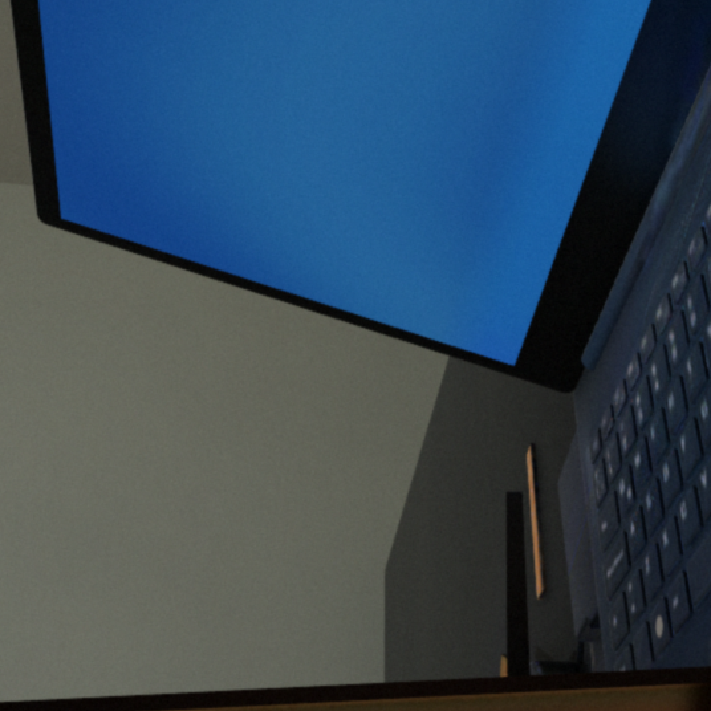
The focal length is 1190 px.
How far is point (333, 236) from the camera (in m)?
0.463
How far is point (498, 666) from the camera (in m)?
0.743
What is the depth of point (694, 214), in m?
0.379
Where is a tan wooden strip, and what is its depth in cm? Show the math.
Position in the image: (537, 517)
Endpoints: (530, 445), (542, 599)
Size in pixels = √((542 - 530)² + (599 - 445)²) = 154 px
True size ≈ 9.1 cm
Depth = focal length × true size / size in pixels = 1190 × 9.1 / 154 = 70.3 cm
